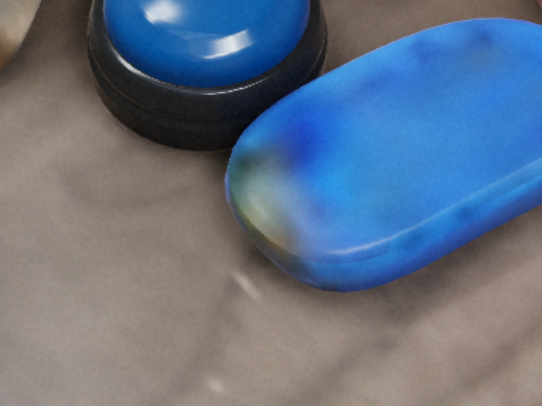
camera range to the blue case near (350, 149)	100 centimetres.
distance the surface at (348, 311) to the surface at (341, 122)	7 centimetres.
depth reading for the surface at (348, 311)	100 centimetres.
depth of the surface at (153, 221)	102 centimetres.
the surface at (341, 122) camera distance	101 centimetres.
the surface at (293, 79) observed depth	103 centimetres.
